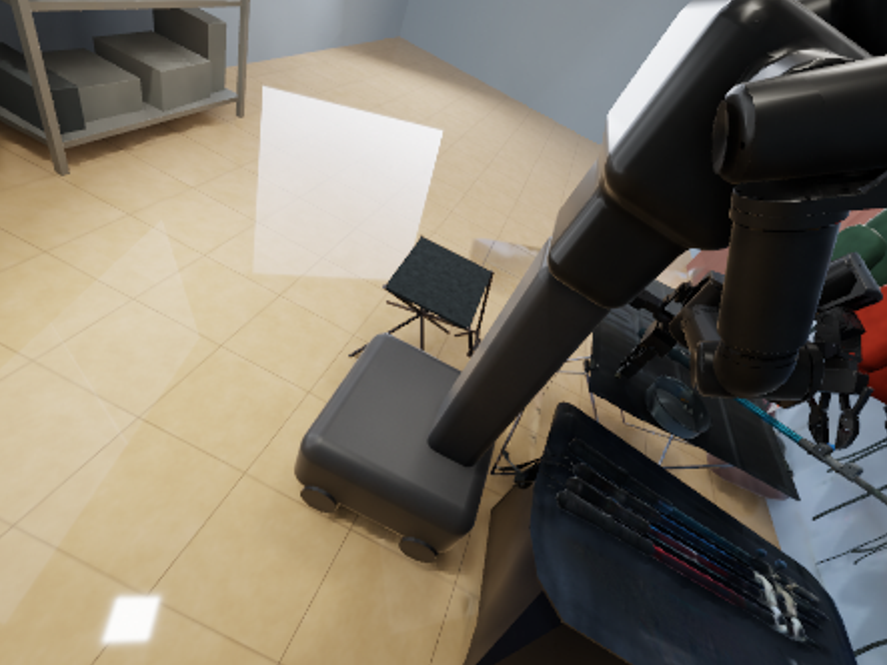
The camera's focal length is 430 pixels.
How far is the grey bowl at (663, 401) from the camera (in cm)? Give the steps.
Actual span ~ 16.6 cm
Opposite edges: (649, 386), (707, 432)
Span in the image = sqrt((707 - 649)**2 + (432 - 386)**2) = 74 px
Depth = focal length * actual span / span in the image = 430 * 16.6 / 74 = 96.5 cm
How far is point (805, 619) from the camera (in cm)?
85.9
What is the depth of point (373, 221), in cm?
210.8
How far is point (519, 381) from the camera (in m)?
0.85
